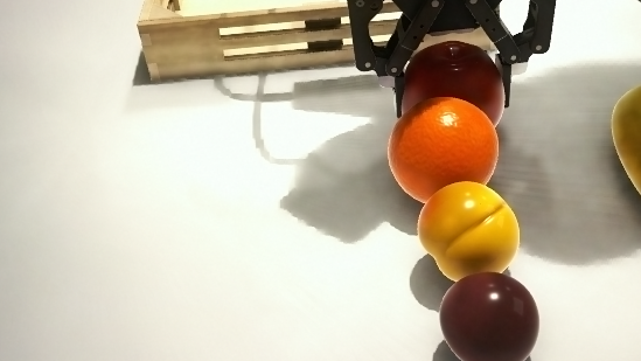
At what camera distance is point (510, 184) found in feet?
1.872

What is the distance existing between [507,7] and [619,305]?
0.381m

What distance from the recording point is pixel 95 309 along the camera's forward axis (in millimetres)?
514

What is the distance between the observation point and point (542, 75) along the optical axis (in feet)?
2.221

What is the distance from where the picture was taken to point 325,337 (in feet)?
1.568

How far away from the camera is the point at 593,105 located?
2.086 feet

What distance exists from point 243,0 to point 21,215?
1.090 ft

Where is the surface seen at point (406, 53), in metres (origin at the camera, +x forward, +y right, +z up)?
(0.578, 0.060, 0.088)

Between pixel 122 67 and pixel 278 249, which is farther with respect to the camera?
pixel 122 67

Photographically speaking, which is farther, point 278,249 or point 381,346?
point 278,249

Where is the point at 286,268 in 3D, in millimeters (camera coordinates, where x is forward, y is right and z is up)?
(526, -21, -55)

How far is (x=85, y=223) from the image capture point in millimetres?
580

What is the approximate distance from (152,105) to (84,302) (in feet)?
0.727

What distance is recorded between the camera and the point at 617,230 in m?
0.524

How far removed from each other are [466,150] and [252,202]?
0.157m

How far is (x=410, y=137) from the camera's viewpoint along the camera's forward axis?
52.2 centimetres

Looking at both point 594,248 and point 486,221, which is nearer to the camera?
point 486,221

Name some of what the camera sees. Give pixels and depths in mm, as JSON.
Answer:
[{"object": "yellow peach", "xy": [466, 238], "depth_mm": 462}, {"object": "orange fruit", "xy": [462, 139], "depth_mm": 513}, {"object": "dark plum", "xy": [476, 327], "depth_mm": 417}]
